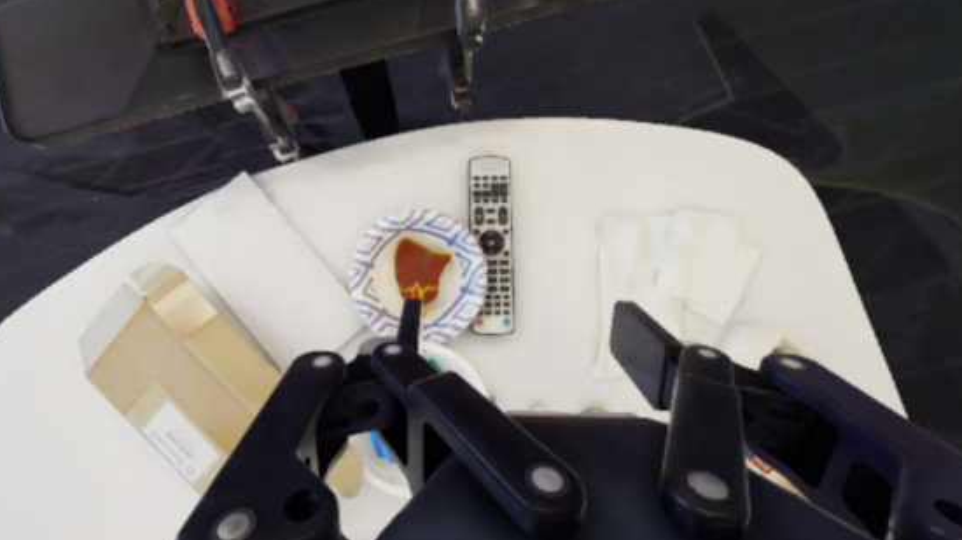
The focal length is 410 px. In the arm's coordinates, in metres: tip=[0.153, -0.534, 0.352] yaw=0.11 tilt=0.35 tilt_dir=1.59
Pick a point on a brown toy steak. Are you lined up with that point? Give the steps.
Brown toy steak: pixel (424, 264)
Where the gripper would land: (452, 287)
Gap right in the image ≈ -0.034 m
Gap up in the image ≈ 0.027 m
Image right, in the arm's axes = (cos(yaw), sin(yaw)) = (cos(0.11), sin(0.11)) = (0.994, 0.110)
Image up, in the arm's axes = (-sin(yaw), cos(yaw)) = (-0.110, 0.994)
Move = gap right × image right + gap up × image up = -0.034 × (0.994, 0.110) + 0.027 × (-0.110, 0.994) = (-0.037, 0.023) m
Target = tip + move = (0.153, -0.534) + (-0.037, 0.023) = (0.116, -0.511) m
Distance to move = √((-0.037)² + 0.023²) = 0.044 m
Lined up (within 0.02 m)? 0.044 ≥ 0.02, so no
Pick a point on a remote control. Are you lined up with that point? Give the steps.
Remote control: pixel (490, 215)
Where the gripper would land: (452, 287)
Gap right in the image ≈ 0.042 m
Gap up in the image ≈ 0.084 m
Image right, in the arm's axes = (cos(yaw), sin(yaw)) = (cos(0.11), sin(0.11)) = (0.994, 0.110)
Image up, in the arm's axes = (-sin(yaw), cos(yaw)) = (-0.110, 0.994)
Move = gap right × image right + gap up × image up = 0.042 × (0.994, 0.110) + 0.084 × (-0.110, 0.994) = (0.033, 0.088) m
Target = tip + move = (0.153, -0.534) + (0.033, 0.088) = (0.186, -0.446) m
Distance to move = √(0.033² + 0.088²) = 0.094 m
Lined up (within 0.02 m)? 0.094 ≥ 0.02, so no
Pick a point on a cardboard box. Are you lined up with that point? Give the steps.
Cardboard box: pixel (146, 343)
Where the gripper would land: (452, 287)
Gap right in the image ≈ -0.312 m
Gap up in the image ≈ -0.056 m
Image right, in the arm's axes = (cos(yaw), sin(yaw)) = (cos(0.11), sin(0.11)) = (0.994, 0.110)
Image up, in the arm's axes = (-sin(yaw), cos(yaw)) = (-0.110, 0.994)
Move = gap right × image right + gap up × image up = -0.312 × (0.994, 0.110) + (-0.056) × (-0.110, 0.994) = (-0.304, -0.090) m
Target = tip + move = (0.153, -0.534) + (-0.304, -0.090) = (-0.151, -0.624) m
Distance to move = √((-0.304)² + (-0.090)²) = 0.317 m
Lined up (within 0.02 m)? 0.317 ≥ 0.02, so no
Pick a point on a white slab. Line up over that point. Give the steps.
White slab: pixel (285, 276)
Where the gripper would land: (452, 287)
Gap right in the image ≈ -0.195 m
Gap up in the image ≈ 0.010 m
Image right, in the arm's axes = (cos(yaw), sin(yaw)) = (cos(0.11), sin(0.11)) = (0.994, 0.110)
Image up, in the arm's axes = (-sin(yaw), cos(yaw)) = (-0.110, 0.994)
Move = gap right × image right + gap up × image up = -0.195 × (0.994, 0.110) + 0.010 × (-0.110, 0.994) = (-0.195, -0.012) m
Target = tip + move = (0.153, -0.534) + (-0.195, -0.012) = (-0.042, -0.546) m
Distance to move = √((-0.195)² + (-0.012)²) = 0.195 m
Lined up before moving (within 0.02 m)? 0.195 ≥ 0.02, so no
